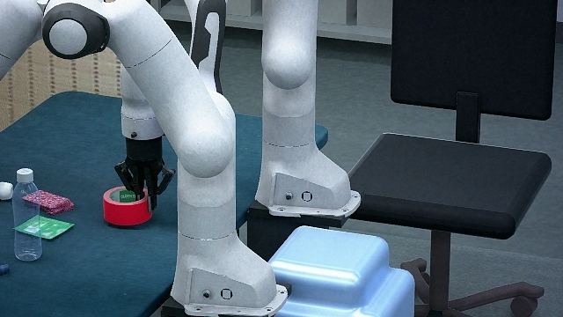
Say how far the green packet at pixel (54,227) is from the surface at (430,284). Answer in a sentence.
=> The distance is about 1.46 m.
Find which of the office chair at pixel (464,177) and the green packet at pixel (54,227) lies farther from the camera. Answer in a sentence.
=> The farther one is the office chair.
How long would a straight line from the office chair at pixel (464,177) to the surface at (15,107) be? Tell me briefly.
=> Close to 1.15 m.
When you look at this picture and think about how far things are from the camera, which would you say is nearer, the surface at (135,202) or the surface at (15,107)? Answer in a sentence.
=> The nearer one is the surface at (135,202).
Estimate how far the surface at (318,140) lies from the clear bottle at pixel (23,249) in the physical scene. Tell me briefly.
=> Estimated: 0.90 m.
Given the surface at (174,255) and the surface at (430,284), return the one closer to the camera. Tell me briefly.
=> The surface at (174,255), by the look of it.
